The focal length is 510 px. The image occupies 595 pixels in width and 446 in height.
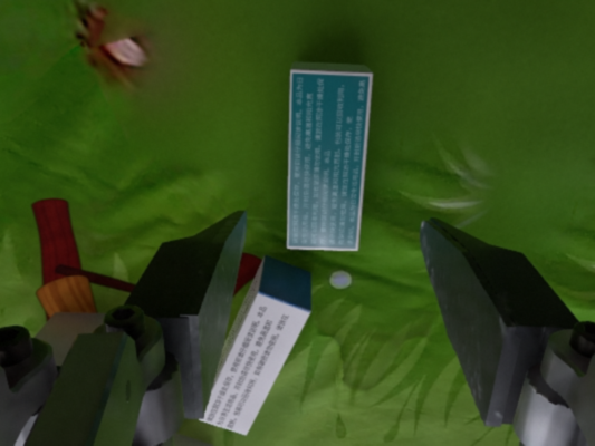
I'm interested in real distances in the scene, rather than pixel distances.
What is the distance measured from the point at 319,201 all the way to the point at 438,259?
8.0 cm

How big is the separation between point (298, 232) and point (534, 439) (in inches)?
5.20

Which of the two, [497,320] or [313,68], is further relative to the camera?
[313,68]

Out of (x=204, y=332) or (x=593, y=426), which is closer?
(x=593, y=426)

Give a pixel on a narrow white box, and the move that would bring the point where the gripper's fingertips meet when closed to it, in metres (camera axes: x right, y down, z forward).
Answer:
(277,321), offset (-0.018, 0.039, 0.069)

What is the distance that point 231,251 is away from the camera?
11.1 centimetres

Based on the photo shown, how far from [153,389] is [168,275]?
0.02 metres

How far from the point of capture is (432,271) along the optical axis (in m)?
0.12

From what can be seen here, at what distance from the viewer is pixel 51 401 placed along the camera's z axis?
0.05 m

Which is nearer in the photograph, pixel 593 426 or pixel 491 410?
pixel 593 426

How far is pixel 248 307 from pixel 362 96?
0.10 meters

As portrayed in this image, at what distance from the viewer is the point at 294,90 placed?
17.6 centimetres

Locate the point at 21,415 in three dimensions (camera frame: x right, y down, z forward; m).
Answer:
(-0.033, 0.023, 0.062)

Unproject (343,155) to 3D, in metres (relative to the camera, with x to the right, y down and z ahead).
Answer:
(0.017, -0.025, 0.184)

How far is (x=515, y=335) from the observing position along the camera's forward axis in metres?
0.08

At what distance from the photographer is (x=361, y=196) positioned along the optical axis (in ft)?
0.62

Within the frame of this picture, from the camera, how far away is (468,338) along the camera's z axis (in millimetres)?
94

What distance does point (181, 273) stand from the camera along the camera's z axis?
0.295 ft
